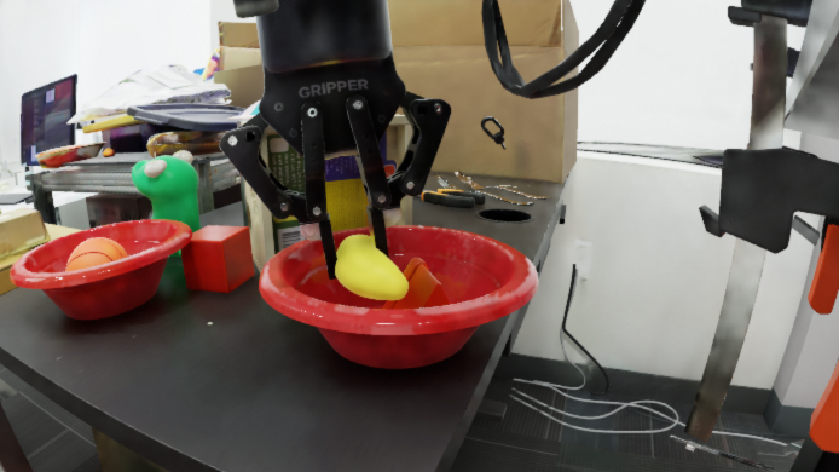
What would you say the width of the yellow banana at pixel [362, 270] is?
approximately 2.8 centimeters
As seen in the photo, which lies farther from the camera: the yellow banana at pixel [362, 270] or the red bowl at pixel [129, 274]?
the red bowl
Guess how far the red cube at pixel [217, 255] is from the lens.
approximately 37.5 centimeters
